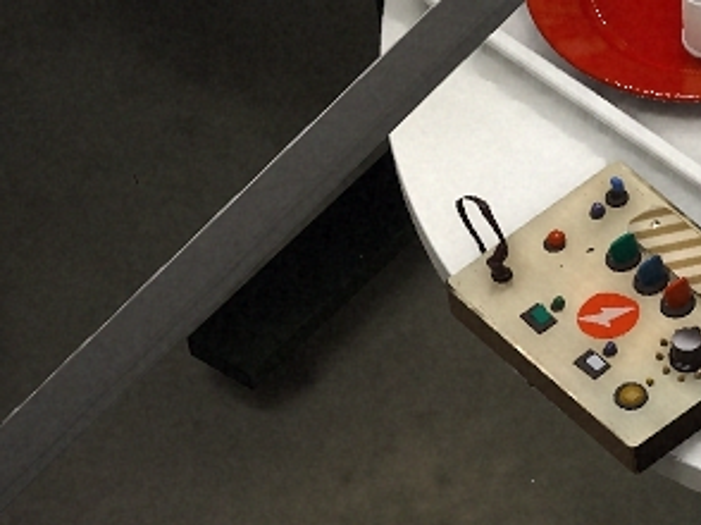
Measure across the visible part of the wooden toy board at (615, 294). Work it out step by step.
Real size ≈ 15.5 cm
Opposite edges: (536, 386), (685, 215)
Apparent size = √((685 - 536)² + (386 - 215)²) = 227 px
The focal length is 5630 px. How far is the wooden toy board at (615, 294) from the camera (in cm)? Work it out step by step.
Distance from the camera = focal length · real size / apparent size = 5630 · 15.5 / 227 = 384.4 cm
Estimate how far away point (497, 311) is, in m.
3.651
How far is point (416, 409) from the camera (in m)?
4.582
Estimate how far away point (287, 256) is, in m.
4.611
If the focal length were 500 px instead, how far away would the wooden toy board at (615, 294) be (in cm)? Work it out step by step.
Distance from the camera = focal length · real size / apparent size = 500 · 15.5 / 227 = 34.1 cm
